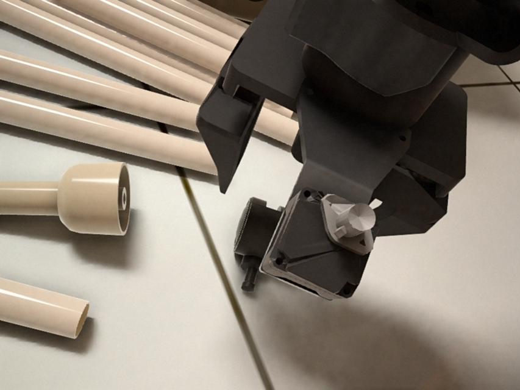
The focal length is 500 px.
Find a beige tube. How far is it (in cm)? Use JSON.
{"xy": [108, 89], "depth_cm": 33.7}
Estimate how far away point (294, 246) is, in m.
0.14
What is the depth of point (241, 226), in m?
0.30
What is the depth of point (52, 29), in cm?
35.7
